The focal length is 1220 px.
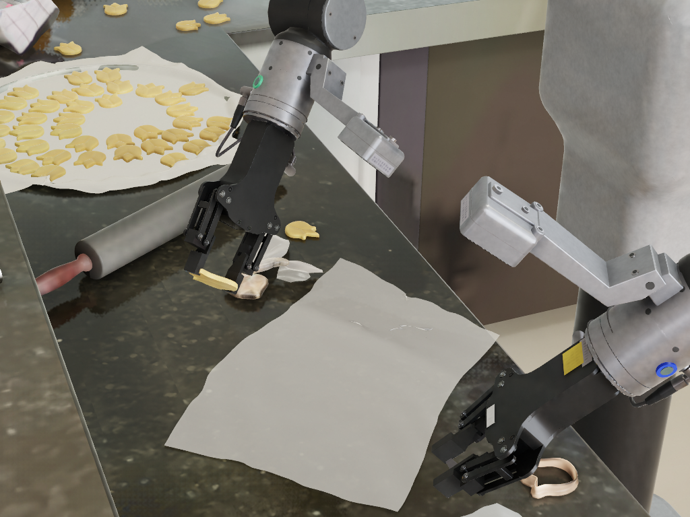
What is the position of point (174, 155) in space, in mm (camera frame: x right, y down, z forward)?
(-234, -141, 1675)

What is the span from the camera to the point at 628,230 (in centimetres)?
130.3

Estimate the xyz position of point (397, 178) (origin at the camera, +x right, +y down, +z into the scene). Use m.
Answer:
(0.106, -0.160, 2.438)

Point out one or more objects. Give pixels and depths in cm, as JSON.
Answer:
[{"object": "tan tulip cookie cutter", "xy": [530, 480], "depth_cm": 113.1}, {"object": "grey rolling pin", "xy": [134, 237], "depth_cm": 142.9}, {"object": "flat greyish-white sheet", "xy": [353, 358], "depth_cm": 129.7}]

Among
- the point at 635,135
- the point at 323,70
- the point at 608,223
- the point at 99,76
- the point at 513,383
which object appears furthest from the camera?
the point at 99,76

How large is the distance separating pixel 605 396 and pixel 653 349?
5.1 cm

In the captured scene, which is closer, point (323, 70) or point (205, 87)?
point (323, 70)

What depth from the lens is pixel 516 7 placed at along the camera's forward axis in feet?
7.510

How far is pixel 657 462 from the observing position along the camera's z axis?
154.9cm

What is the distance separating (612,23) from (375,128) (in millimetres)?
323

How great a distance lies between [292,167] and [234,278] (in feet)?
0.396

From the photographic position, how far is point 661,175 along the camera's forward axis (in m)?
1.213

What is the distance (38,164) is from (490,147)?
1.106m

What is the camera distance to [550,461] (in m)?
1.150

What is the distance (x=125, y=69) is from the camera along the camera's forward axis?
1.941m

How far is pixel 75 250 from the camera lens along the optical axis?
141.8 cm

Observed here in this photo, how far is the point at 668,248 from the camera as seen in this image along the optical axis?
4.290 feet

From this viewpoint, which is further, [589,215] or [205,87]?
[205,87]
